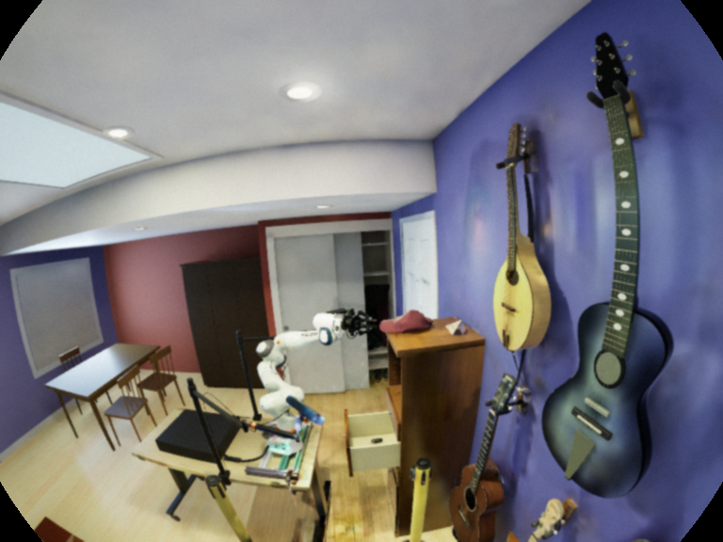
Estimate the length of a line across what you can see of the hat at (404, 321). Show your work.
Physical size ≈ 24.8 cm
Endpoints: (379, 327), (428, 317)
Apparent size = √((428 - 379)² + (327 - 317)²) = 50 px
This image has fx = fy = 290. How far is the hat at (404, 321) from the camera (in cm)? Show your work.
Depth = focal length × physical size / apparent size = 290 × 24.8 / 50 = 143.8 cm
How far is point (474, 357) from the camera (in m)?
1.188
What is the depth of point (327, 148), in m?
1.607
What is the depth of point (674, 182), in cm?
29.2
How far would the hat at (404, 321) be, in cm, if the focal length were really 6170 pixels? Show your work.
Depth = focal length × physical size / apparent size = 6170 × 24.8 / 50 = 3060.3 cm
